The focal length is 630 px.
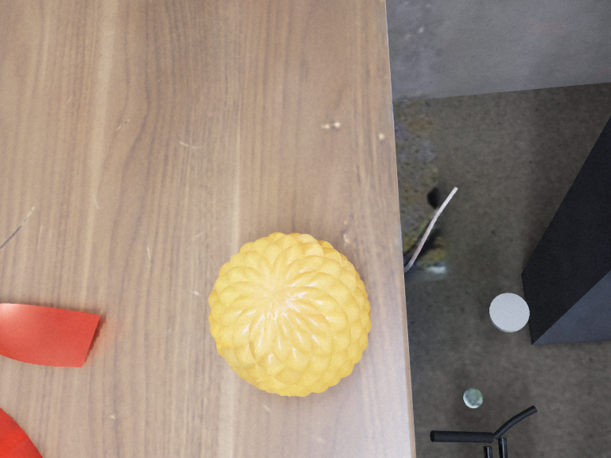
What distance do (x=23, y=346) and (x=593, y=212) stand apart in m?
0.623

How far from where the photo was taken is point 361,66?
1.489 feet

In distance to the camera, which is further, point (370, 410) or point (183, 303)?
point (183, 303)

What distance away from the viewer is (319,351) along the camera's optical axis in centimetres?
30.5

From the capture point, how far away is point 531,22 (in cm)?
116.3

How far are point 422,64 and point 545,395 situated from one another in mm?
686

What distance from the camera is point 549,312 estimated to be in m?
1.020

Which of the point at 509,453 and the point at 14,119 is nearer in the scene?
the point at 14,119

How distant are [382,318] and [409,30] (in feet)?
2.995

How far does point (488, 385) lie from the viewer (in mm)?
1187

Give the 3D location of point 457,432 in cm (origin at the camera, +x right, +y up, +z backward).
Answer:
(20.1, -27.0, -83.3)

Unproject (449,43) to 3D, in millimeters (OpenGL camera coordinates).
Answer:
(278, 360, -1220)

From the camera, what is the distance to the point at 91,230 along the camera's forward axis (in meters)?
0.448

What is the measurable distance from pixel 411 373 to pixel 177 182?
88.2 centimetres

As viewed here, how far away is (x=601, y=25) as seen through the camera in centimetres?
117.1

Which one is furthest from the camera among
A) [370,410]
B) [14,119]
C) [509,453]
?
[509,453]

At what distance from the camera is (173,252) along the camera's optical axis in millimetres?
431
